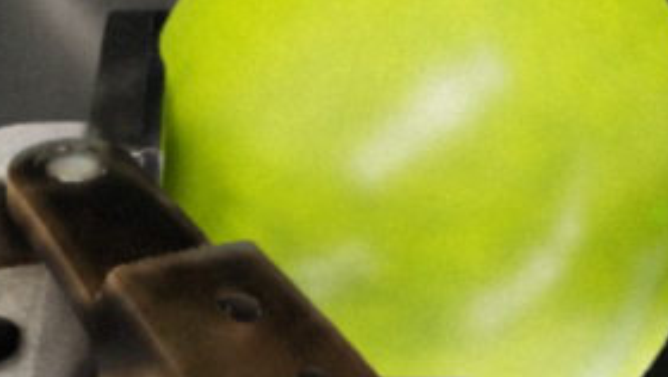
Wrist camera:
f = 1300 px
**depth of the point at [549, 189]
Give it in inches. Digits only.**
4.6

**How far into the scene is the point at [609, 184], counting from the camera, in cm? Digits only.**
12.0

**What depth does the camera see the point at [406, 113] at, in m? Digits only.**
0.117

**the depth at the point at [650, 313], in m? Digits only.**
0.129

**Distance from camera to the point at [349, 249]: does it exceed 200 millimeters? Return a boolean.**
false

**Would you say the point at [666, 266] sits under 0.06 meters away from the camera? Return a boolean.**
false

